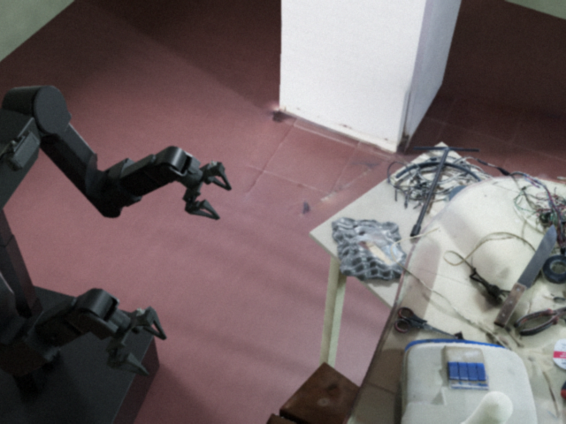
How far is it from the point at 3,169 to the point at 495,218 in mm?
1171

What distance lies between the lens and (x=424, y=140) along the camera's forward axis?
3745 millimetres

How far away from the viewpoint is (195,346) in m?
3.016

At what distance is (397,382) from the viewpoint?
170.4 centimetres

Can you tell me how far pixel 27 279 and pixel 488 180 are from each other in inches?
51.92

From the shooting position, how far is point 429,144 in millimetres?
3727

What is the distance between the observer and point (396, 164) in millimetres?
3640

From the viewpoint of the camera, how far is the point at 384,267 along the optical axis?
7.355 ft

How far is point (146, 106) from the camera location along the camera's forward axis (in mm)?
3853

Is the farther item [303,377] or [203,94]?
[203,94]

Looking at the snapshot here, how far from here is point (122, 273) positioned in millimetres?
3224

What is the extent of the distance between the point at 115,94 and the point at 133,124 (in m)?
0.227

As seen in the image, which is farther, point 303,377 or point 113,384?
point 303,377

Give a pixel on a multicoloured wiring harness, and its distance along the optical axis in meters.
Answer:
(549,214), 1.979 meters

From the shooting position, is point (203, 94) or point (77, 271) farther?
point (203, 94)

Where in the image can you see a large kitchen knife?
(512, 303)

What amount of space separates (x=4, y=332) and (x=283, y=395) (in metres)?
1.245

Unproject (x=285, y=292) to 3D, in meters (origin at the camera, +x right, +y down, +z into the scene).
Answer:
(0.009, 0.318, 3.180)

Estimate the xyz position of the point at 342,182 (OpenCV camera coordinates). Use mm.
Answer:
(263, -130, 3564)
